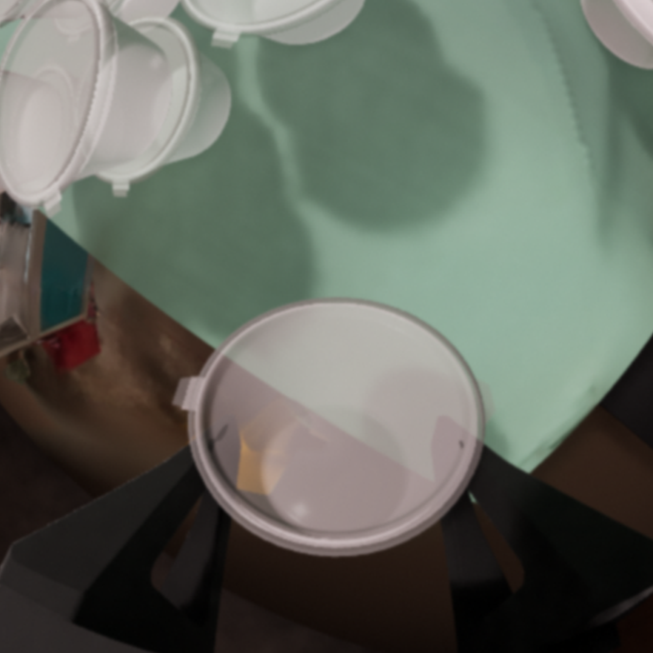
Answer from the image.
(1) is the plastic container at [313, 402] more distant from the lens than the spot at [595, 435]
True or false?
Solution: False
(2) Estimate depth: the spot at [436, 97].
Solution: 118 mm
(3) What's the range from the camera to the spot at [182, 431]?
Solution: 1101 mm
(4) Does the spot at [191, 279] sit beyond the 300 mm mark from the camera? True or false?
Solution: False
